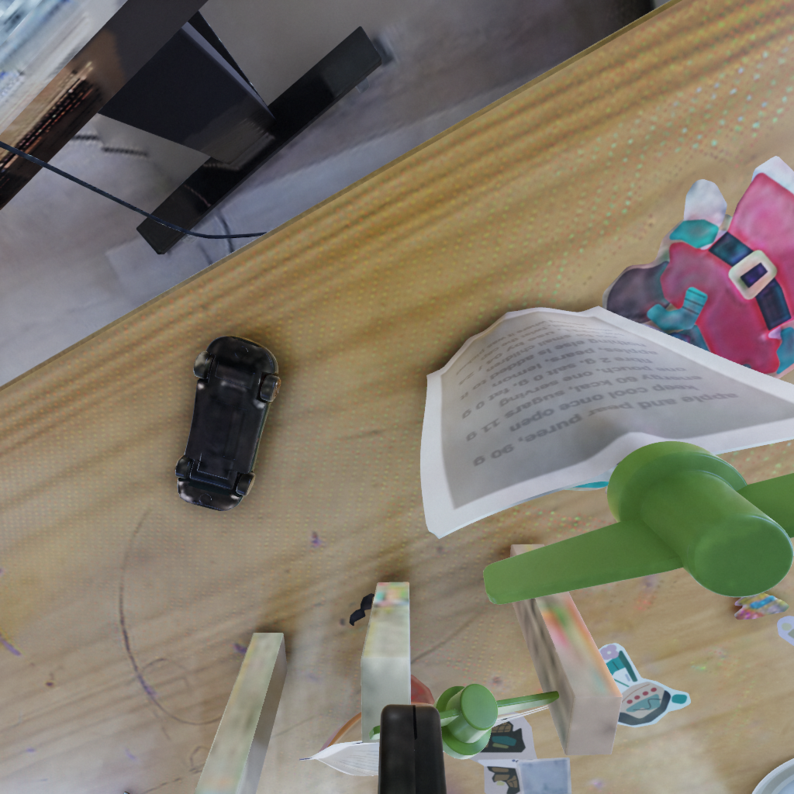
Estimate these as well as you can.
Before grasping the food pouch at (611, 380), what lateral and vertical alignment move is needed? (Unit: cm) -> 5 centimeters to the right and 7 centimeters up.
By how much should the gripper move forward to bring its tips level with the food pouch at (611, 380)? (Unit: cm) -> Close to 4 centimeters.
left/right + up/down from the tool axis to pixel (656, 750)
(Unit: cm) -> Shift 14 centimeters to the right and 16 centimeters down.
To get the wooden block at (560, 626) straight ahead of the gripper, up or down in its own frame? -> In the tool frame, the vertical direction toward the wooden block at (560, 626) is down.
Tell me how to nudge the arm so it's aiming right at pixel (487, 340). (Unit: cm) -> 3 centimeters to the right and 6 centimeters up.
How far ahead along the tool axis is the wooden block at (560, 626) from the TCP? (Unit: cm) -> 6 centimeters from the fingertips.
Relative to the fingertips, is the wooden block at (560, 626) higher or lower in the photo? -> In the photo, the wooden block at (560, 626) appears higher than the fingertips.
